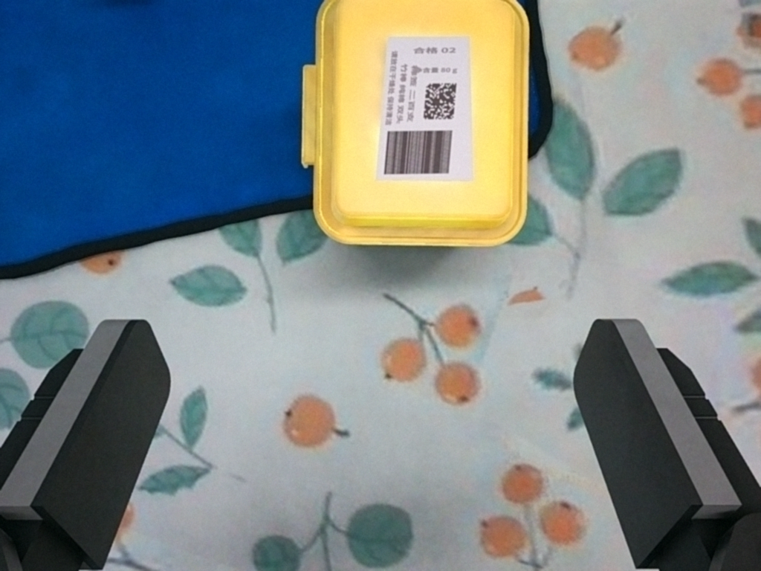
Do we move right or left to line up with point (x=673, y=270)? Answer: Right, no doubt.
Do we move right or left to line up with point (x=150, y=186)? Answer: Left, no doubt.
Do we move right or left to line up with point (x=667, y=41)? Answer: Right, no doubt.
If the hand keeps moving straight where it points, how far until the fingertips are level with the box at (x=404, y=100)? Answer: Looks like 9.1 centimeters.
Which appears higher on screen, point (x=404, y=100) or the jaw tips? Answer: In the camera image, point (x=404, y=100) appears higher than the jaw tips.
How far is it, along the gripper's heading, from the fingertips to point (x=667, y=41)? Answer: Close to 19.1 centimeters.
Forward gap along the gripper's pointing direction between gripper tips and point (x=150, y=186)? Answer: It's 13.5 centimeters.
